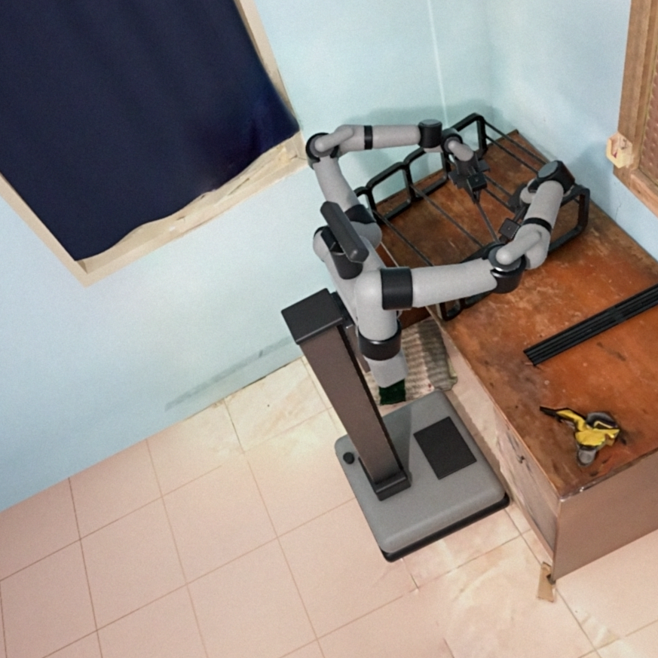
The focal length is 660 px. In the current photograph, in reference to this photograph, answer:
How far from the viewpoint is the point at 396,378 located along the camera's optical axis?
5.787 ft

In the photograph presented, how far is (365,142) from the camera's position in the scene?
1.753 metres

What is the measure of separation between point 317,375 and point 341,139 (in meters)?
0.615

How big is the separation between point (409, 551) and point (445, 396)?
58.0cm

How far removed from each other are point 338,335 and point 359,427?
463 mm

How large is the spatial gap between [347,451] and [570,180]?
1.343 m

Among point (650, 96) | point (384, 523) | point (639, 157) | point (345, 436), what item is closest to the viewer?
point (650, 96)

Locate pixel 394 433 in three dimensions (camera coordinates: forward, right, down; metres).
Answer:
(2.478, 0.246, 0.389)

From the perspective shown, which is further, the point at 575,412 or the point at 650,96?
the point at 575,412

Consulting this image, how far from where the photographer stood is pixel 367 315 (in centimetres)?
137.6

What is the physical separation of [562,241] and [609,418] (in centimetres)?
59.6

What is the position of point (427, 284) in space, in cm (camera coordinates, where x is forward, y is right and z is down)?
(133.6, 19.7, -8.7)

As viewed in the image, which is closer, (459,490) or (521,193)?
(521,193)

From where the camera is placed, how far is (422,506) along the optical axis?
2299 mm

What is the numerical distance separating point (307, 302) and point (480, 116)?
1007mm

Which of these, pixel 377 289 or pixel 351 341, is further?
pixel 351 341

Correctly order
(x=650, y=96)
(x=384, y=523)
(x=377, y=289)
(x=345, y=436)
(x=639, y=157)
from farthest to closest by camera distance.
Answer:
(x=345, y=436)
(x=384, y=523)
(x=639, y=157)
(x=650, y=96)
(x=377, y=289)

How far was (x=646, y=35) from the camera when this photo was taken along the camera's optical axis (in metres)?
1.466

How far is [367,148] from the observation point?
1772mm

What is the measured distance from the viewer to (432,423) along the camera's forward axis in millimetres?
2463

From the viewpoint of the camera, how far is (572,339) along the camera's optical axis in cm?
185.5

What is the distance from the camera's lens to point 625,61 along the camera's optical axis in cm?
157.4

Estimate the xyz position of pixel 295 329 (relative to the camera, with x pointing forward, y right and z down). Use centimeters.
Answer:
(155.7, -7.8, 0.1)
